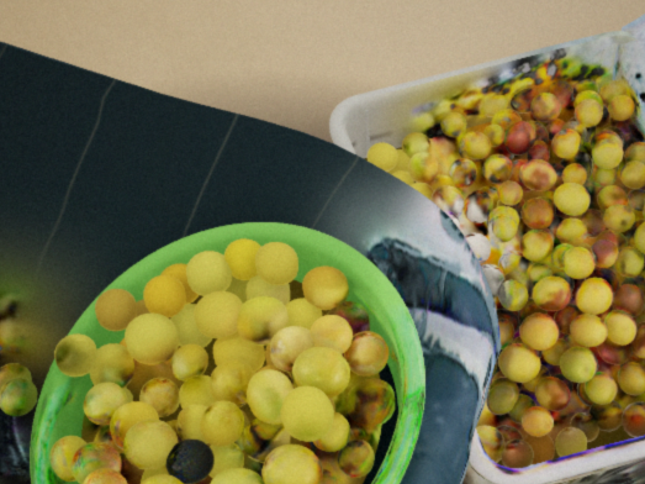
Between the surface at 230,329 and the surface at 553,287, the object deeper in the scene is the surface at 553,287.
Given the surface at 408,424 and the surface at 79,419, the farther one from the lens is the surface at 79,419.
For the surface at 513,211 versus the fruit @ 185,463, closer to the camera is the fruit @ 185,463.
The picture puts the surface at 280,280 at a depth of 634 mm.
The z-distance from the camera to the surface at 172,280 is 645 mm.
